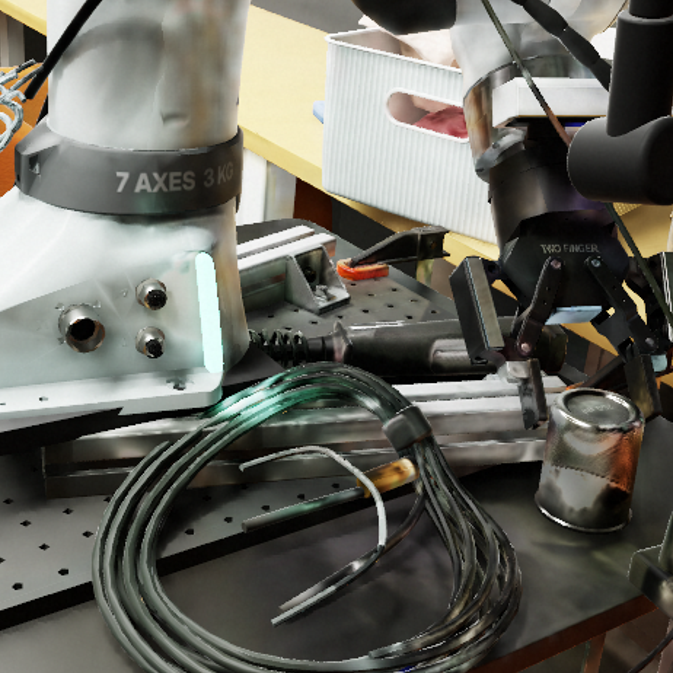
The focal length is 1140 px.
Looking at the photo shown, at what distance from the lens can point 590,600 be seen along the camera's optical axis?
62.1 centimetres

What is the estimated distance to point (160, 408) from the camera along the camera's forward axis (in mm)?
645

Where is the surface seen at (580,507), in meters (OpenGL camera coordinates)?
(0.144, -0.101, -0.675)

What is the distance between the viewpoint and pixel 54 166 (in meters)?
0.627

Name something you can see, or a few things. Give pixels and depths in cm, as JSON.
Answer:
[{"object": "silver metal cup", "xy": [579, 498], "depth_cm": 67.3}]

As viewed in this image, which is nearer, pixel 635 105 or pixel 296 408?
pixel 635 105

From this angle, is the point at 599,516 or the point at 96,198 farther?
the point at 599,516

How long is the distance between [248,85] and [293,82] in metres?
0.076

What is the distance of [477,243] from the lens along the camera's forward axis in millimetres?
1135

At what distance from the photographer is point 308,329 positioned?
0.880 metres

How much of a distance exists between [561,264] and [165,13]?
0.275 meters

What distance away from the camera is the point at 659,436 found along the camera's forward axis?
0.799 m

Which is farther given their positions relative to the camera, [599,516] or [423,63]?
[423,63]

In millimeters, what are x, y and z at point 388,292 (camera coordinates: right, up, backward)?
(43, 37, -963)

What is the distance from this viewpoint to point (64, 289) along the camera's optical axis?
61.9 cm

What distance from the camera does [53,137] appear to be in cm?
63.2

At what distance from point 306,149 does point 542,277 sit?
744mm

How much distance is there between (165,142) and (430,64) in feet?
1.749
